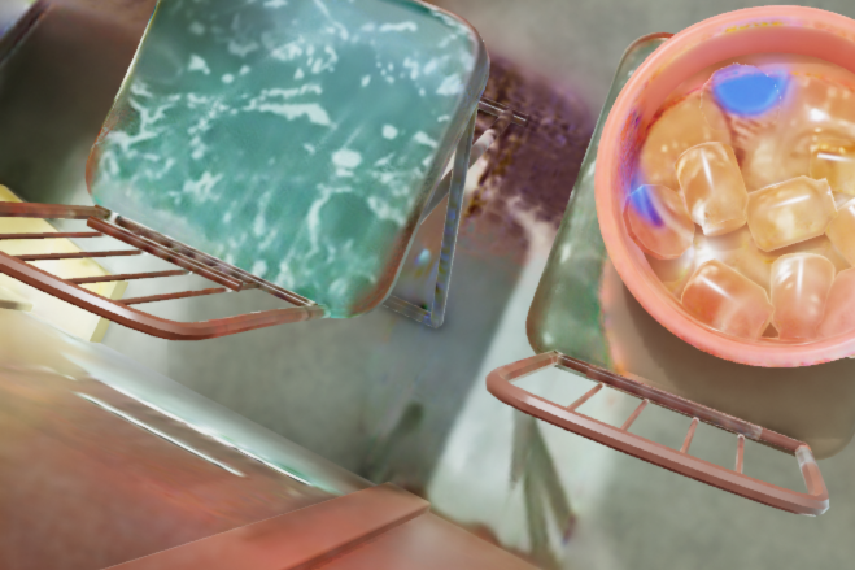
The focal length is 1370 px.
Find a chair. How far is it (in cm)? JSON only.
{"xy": [327, 192], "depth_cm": 148.5}
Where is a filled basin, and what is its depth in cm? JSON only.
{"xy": [819, 164], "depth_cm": 135.4}
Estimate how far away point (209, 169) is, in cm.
150.5
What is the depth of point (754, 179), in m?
1.373
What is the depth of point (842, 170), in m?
1.348
